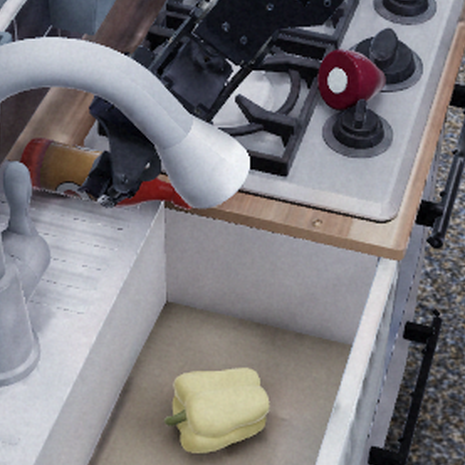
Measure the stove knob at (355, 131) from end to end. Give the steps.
Physical size ≈ 3.2 cm
Edges: (340, 143), (377, 115)
Size in pixels = √((377 − 340)² + (143 − 115)²) = 46 px
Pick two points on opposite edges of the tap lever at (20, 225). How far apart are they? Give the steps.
Physical size ≈ 6.1 cm
Edges: (5, 169), (32, 270)
Size in pixels = √((32 − 5)² + (270 − 169)²) = 105 px
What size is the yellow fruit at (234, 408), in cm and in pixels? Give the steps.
Physical size ≈ 6.1 cm
Edges: (173, 414), (270, 406)
Size in pixels = √((270 − 173)² + (414 − 406)²) = 97 px
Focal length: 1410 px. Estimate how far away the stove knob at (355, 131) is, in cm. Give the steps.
Depth = focal length × physical size ÷ size in pixels = 1410 × 3.2 ÷ 46 = 98.1 cm
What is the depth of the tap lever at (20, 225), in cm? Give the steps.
Depth = focal length × physical size ÷ size in pixels = 1410 × 6.1 ÷ 105 = 81.9 cm
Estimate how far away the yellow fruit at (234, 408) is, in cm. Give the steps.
Depth = focal length × physical size ÷ size in pixels = 1410 × 6.1 ÷ 97 = 88.7 cm
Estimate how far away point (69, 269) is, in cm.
87.9
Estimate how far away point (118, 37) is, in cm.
105.4
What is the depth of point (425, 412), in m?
1.478
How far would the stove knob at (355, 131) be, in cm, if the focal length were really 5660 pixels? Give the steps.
Depth = focal length × physical size ÷ size in pixels = 5660 × 3.2 ÷ 46 = 393.7 cm
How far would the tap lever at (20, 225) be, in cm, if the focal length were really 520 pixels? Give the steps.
Depth = focal length × physical size ÷ size in pixels = 520 × 6.1 ÷ 105 = 30.2 cm
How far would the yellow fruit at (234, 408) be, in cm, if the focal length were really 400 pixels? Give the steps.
Depth = focal length × physical size ÷ size in pixels = 400 × 6.1 ÷ 97 = 25.2 cm
